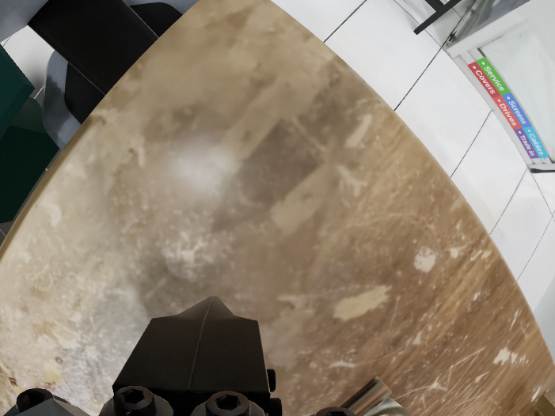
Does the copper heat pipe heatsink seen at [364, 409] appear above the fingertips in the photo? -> No.
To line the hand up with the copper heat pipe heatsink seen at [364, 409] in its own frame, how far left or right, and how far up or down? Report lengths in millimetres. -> Go 72 millimetres to the right and 72 millimetres down.
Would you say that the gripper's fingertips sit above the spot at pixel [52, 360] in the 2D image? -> Yes.
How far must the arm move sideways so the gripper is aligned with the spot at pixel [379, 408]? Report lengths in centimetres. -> Looks like 8.2 centimetres to the right.
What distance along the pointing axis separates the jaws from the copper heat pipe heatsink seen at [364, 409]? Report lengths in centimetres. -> 1.5 centimetres forward.
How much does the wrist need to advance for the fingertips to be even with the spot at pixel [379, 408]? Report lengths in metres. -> It's 0.017 metres.
